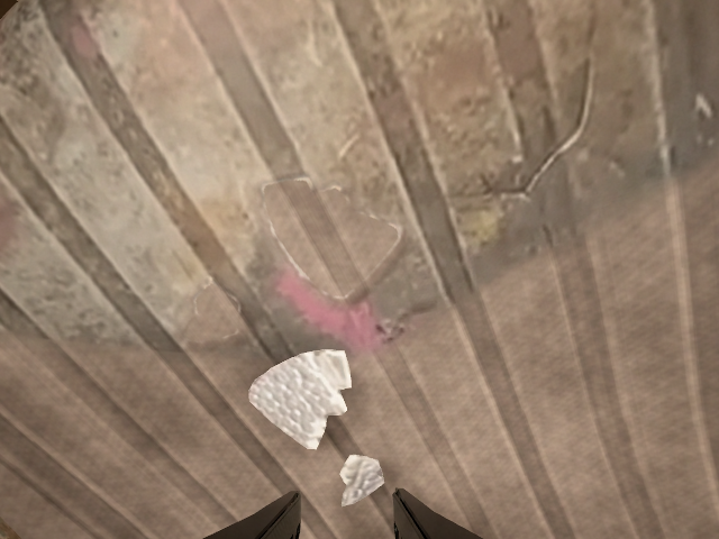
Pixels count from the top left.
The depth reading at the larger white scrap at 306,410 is 127 mm.
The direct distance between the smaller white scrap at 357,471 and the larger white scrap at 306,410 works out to 37 mm.
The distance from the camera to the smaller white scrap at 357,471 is 131 mm.
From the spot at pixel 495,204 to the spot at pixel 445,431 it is 122 mm.
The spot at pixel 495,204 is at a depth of 115 mm.
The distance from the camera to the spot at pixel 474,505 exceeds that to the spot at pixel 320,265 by 53 mm.
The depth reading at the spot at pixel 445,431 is 159 mm.
